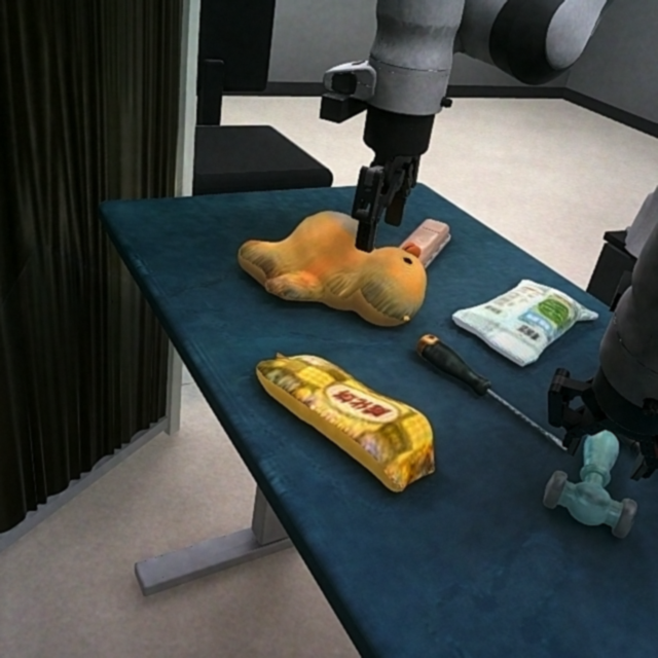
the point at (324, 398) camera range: 679 mm.
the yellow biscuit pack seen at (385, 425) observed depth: 647 mm.
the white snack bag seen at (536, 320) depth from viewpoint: 878 mm.
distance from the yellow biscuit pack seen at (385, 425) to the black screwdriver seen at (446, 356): 177 mm.
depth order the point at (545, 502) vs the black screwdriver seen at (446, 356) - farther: The black screwdriver seen at (446, 356).
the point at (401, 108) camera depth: 739 mm.
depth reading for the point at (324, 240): 862 mm.
